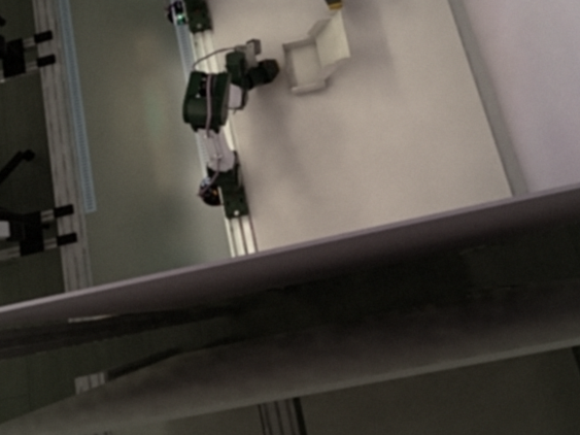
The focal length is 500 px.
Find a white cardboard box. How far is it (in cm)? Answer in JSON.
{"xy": [334, 51], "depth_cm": 139.7}
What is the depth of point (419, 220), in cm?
48.6
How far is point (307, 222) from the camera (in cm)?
142.5
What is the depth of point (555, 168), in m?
1.181
